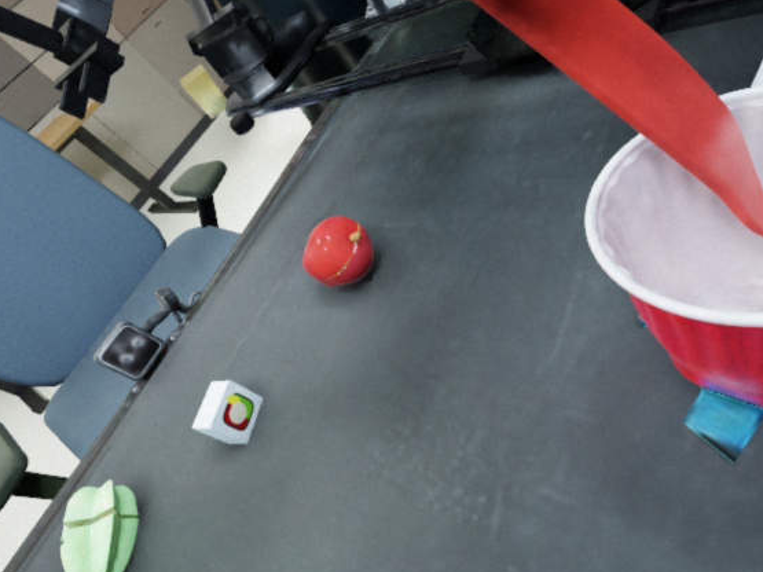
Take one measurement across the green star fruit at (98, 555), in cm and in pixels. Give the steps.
True size ≈ 5.0 cm
Edges: (60, 548), (127, 561)
Size in pixels = √((127 - 60)² + (561 - 548)²) = 68 px
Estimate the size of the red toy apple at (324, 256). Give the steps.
True size ≈ 5.6 cm
Edges: (314, 278), (345, 217)
Size in pixels = √((345 - 314)² + (278 - 217)²) = 68 px
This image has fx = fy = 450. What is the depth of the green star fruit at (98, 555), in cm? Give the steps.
Distance from the camera = focal length × true size / size in pixels = 450 × 5.0 / 68 = 33.1 cm
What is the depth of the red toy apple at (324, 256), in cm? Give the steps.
Distance from the camera = focal length × true size / size in pixels = 450 × 5.6 / 68 = 37.1 cm
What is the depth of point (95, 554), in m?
0.321
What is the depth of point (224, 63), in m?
0.721
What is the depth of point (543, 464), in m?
0.234
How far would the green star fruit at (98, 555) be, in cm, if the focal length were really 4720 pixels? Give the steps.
Distance from the camera = focal length × true size / size in pixels = 4720 × 5.0 / 68 = 347.1 cm
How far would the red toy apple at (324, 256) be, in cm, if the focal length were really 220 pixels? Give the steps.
Distance from the camera = focal length × true size / size in pixels = 220 × 5.6 / 68 = 18.1 cm
